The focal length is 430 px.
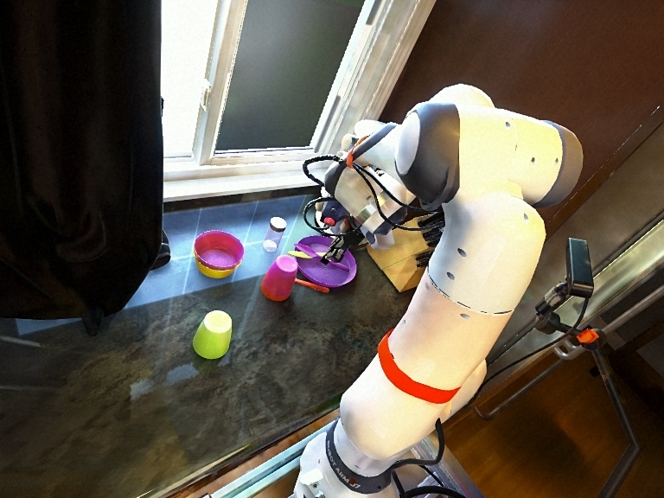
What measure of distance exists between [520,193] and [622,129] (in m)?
0.559

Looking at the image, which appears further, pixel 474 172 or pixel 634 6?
pixel 634 6

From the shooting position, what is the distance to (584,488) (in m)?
2.129

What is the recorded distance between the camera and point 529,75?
962mm

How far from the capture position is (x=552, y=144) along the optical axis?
18.43 inches

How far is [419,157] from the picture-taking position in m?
0.452

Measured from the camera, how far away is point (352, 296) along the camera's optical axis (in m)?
1.167

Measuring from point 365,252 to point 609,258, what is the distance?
63.2 centimetres

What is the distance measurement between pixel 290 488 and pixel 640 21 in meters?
1.098

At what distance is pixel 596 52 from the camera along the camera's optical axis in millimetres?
854

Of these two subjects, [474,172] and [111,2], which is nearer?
[474,172]

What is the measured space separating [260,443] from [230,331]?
224 millimetres

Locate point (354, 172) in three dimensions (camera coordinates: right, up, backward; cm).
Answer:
(4.2, 14.5, -80.9)

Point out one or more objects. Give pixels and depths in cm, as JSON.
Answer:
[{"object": "pink bowl", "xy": [214, 252], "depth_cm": 107.8}, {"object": "pink cup", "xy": [284, 271], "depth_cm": 100.4}, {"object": "yellow-green cup", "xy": [213, 344], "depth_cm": 86.5}, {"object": "spice bottle", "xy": [268, 244], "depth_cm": 115.2}]

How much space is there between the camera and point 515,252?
1.396 ft

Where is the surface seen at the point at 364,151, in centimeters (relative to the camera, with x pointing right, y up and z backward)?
(5.5, 16.6, -73.0)

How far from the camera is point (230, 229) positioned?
1.176 meters

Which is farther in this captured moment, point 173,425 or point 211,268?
point 211,268
